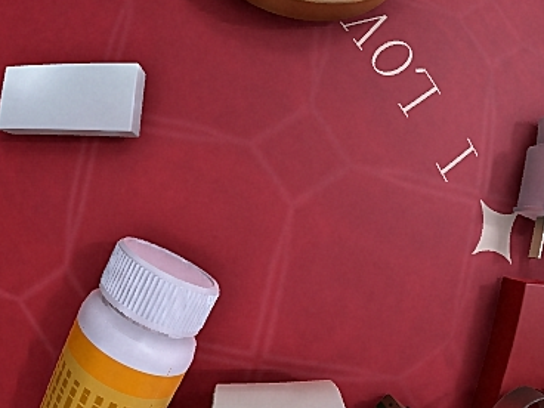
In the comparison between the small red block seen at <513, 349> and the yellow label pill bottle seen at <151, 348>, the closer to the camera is the yellow label pill bottle.
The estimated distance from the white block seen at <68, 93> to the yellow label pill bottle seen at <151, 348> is 82 millimeters.
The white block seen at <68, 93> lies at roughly 112 millimeters from the camera.
